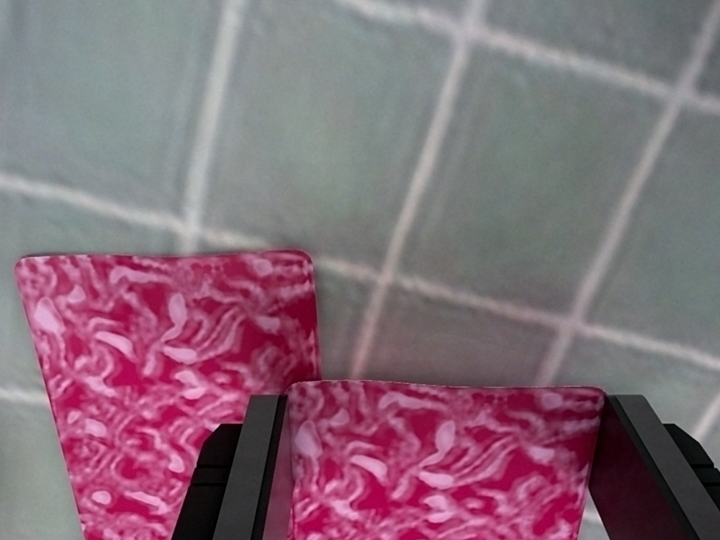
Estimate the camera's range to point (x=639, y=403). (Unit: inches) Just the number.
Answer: 4.6
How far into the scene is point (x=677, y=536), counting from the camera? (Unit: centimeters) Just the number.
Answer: 9.1
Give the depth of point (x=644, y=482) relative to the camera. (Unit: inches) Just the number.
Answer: 4.0
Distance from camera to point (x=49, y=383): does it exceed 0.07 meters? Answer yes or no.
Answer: Yes
